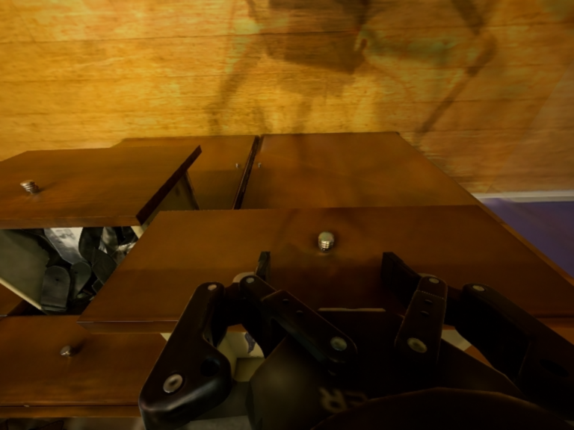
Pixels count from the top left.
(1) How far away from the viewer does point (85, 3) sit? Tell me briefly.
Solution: Roughly 81.6 centimetres from the viewpoint.
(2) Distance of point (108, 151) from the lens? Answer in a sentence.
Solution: Its depth is about 40.9 centimetres.
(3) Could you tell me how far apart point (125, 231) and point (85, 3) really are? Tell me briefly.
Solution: Looks like 106.8 centimetres.
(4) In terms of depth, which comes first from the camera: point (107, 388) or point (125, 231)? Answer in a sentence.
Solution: The nearer one is point (107, 388).
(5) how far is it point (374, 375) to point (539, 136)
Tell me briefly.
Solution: Looks like 175.5 centimetres.
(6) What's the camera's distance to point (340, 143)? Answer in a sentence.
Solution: The camera is 100.7 centimetres from point (340, 143).
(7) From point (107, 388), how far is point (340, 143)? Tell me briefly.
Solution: Around 104.6 centimetres.
